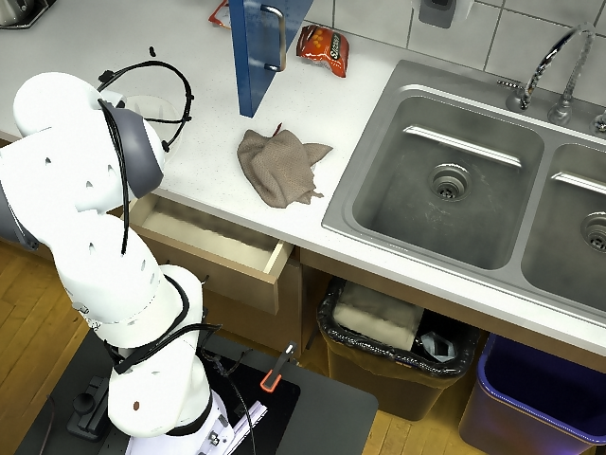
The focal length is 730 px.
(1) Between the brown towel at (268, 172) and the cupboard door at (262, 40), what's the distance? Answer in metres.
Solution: Straight line: 0.66 meters.
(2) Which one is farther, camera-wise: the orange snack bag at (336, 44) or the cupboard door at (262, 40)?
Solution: Farther: the orange snack bag
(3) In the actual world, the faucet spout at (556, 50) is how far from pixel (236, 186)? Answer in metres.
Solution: Around 0.73 meters, point to point.
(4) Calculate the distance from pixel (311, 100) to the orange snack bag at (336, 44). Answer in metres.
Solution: Roughly 0.16 meters.
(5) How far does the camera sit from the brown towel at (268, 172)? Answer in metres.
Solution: Roughly 1.60 meters from the viewpoint.
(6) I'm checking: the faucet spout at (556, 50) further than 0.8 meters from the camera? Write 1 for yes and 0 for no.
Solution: 1
